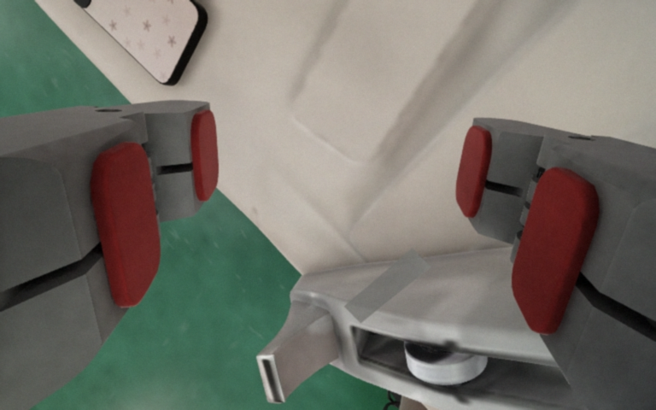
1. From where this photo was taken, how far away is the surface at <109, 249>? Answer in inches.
2.3 inches.
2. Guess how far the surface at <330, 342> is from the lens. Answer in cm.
24.8 centimeters.
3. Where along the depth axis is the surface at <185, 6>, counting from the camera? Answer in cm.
26.7 centimeters.
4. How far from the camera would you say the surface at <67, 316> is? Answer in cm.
5.2 centimeters.
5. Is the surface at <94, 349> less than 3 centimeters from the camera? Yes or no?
No.
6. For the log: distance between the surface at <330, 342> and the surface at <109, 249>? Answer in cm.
21.7 centimeters.
